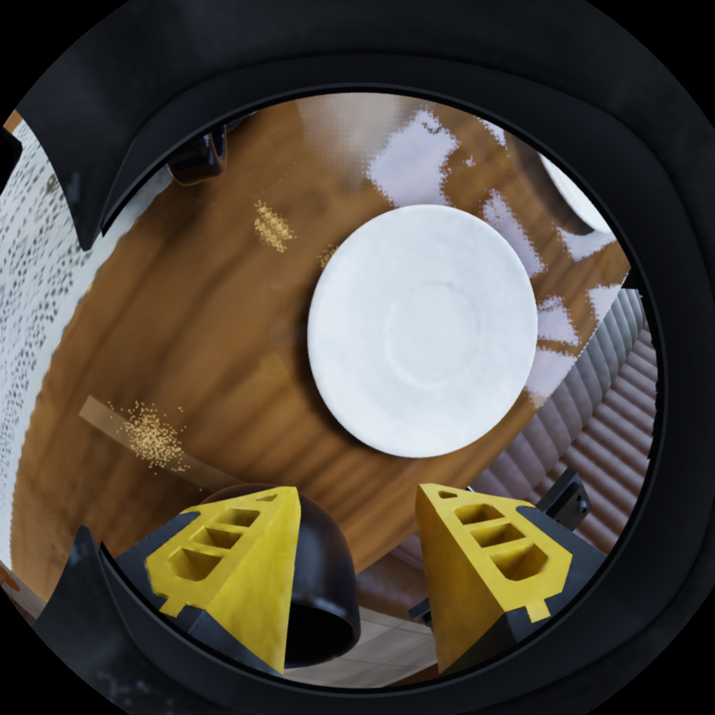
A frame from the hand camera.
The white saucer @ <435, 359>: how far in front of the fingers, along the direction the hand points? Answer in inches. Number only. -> 2.7
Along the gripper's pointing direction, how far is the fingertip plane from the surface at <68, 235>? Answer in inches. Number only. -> 1.7
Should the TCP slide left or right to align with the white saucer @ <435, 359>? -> right
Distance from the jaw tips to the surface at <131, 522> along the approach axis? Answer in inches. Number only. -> 0.9
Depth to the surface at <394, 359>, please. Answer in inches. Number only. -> 5.7
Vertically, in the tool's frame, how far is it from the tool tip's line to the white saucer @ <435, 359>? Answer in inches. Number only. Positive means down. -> -1.0
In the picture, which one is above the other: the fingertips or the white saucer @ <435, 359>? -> the white saucer @ <435, 359>
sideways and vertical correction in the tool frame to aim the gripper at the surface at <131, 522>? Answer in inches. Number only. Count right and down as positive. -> [-6.1, 3.0]
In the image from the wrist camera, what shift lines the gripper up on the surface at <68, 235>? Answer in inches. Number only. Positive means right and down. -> [-6.5, -4.3]
